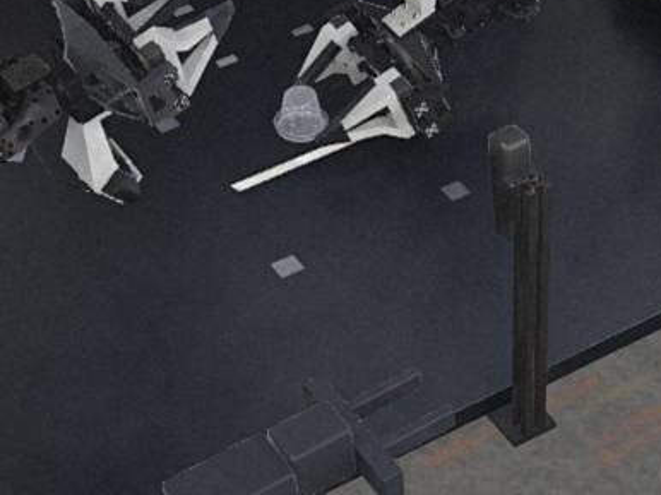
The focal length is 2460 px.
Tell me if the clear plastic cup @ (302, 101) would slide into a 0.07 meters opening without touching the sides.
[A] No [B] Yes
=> B
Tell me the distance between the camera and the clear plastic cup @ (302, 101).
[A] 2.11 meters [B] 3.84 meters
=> A
